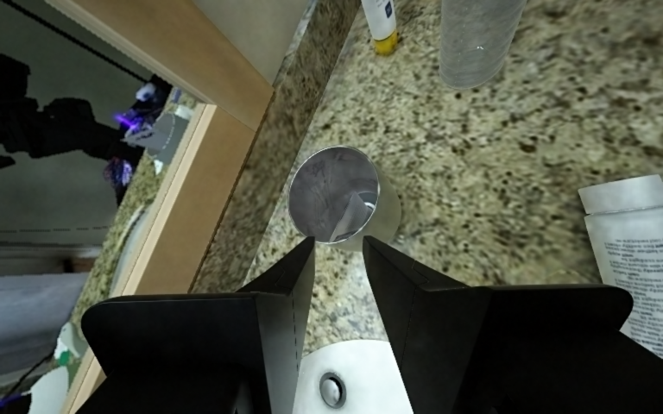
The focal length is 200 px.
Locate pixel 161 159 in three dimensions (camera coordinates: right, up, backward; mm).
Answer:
(-167, 47, -196)

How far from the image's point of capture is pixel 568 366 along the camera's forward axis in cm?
3.1

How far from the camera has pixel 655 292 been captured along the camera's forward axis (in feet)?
0.41

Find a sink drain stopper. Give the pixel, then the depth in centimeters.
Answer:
(332,389), 36.3 centimeters

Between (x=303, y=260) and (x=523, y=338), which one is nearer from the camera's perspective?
(x=523, y=338)

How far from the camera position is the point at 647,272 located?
128 millimetres

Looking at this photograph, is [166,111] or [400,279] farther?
[166,111]

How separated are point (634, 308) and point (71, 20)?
42.0cm

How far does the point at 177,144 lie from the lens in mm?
203

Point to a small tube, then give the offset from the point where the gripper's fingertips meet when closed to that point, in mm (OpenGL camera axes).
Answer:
(346,225), offset (6, 8, -24)

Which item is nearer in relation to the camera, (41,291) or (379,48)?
(41,291)

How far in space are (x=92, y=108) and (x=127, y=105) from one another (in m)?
0.02

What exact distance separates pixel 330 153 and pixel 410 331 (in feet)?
0.46

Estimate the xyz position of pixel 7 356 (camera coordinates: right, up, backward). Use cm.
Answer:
(-25.3, -11.7, -15.7)

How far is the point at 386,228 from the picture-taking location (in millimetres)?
169

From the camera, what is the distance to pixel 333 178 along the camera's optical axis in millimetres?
216

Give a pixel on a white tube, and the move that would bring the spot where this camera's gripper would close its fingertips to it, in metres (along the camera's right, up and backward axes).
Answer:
[383,12], offset (0.059, 0.256, -0.132)

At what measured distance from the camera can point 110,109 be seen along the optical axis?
16.0 cm

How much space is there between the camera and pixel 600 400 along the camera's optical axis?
27mm
